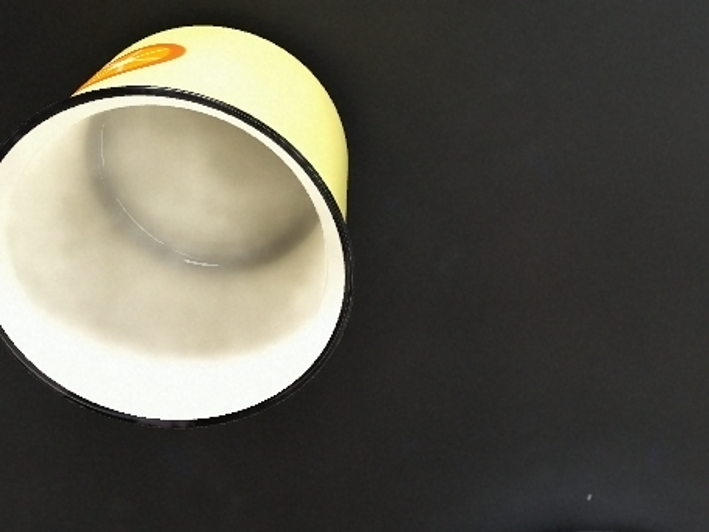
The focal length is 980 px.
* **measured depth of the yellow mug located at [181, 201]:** 32 cm
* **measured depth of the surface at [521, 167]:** 32 cm
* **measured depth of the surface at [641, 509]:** 38 cm
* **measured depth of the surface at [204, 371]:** 28 cm
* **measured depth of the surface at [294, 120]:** 25 cm
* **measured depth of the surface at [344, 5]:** 30 cm
